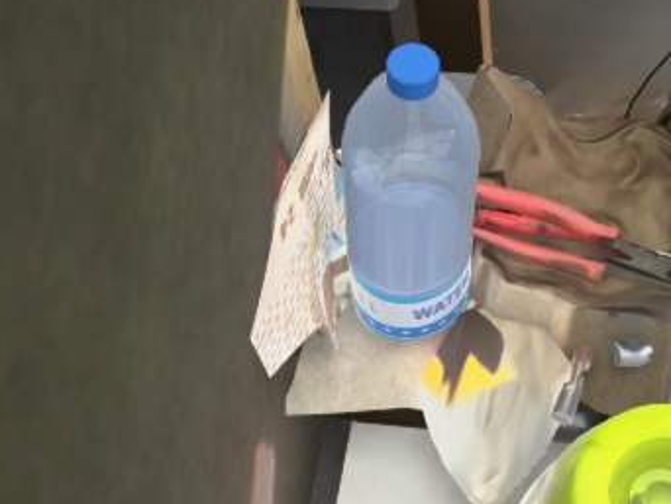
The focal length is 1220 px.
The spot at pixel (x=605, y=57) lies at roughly 200 cm from the camera.
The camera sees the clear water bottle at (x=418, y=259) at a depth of 77 cm.
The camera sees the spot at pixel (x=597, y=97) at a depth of 196 cm.
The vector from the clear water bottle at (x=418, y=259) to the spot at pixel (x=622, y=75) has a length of 131 cm.
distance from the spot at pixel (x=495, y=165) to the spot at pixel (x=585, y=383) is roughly 19 cm
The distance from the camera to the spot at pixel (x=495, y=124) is 94 cm.
